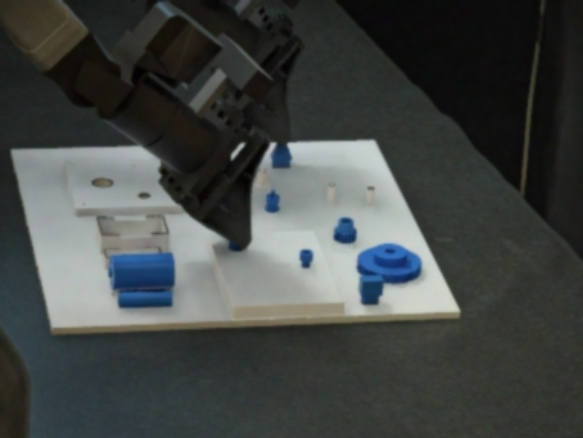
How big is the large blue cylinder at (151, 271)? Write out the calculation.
Real size ≈ 6.4 cm
Opposite edges: (107, 273), (175, 270)
Size in the image = sqrt((175 - 107)^2 + (273 - 270)^2) = 68 px
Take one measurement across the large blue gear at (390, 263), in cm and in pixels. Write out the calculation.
Real size ≈ 6.4 cm
Opposite edges: (359, 253), (420, 273)
Size in the image = sqrt((420 - 359)^2 + (273 - 253)^2) = 64 px
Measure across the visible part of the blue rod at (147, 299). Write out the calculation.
Real size ≈ 5.0 cm
Opposite edges: (118, 299), (172, 299)
Size in the image = 172 - 118 = 54 px
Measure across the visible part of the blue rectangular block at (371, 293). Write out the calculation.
Real size ≈ 2.9 cm
Opposite edges: (371, 275), (371, 304)
Size in the image = 304 - 275 = 29 px
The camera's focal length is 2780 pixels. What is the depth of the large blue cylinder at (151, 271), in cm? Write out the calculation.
Depth = focal length * real size / size in the image = 2780 * 6.4 / 68 = 261.6 cm
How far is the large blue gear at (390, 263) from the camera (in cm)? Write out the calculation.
Depth = focal length * real size / size in the image = 2780 * 6.4 / 64 = 278.0 cm
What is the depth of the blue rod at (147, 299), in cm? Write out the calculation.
Depth = focal length * real size / size in the image = 2780 * 5.0 / 54 = 257.4 cm
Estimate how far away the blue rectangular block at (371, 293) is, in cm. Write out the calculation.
Depth = focal length * real size / size in the image = 2780 * 2.9 / 29 = 278.0 cm
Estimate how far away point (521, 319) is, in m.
2.62
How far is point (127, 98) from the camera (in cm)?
251.9
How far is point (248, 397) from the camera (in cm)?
244.9
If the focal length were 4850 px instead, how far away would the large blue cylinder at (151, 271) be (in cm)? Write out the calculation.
Depth = focal length * real size / size in the image = 4850 * 6.4 / 68 = 456.5 cm
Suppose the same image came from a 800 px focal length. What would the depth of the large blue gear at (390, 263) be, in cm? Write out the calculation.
Depth = focal length * real size / size in the image = 800 * 6.4 / 64 = 80.0 cm
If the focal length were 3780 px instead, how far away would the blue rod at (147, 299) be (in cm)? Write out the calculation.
Depth = focal length * real size / size in the image = 3780 * 5.0 / 54 = 350.0 cm
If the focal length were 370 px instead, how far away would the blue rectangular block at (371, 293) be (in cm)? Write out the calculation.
Depth = focal length * real size / size in the image = 370 * 2.9 / 29 = 37.0 cm
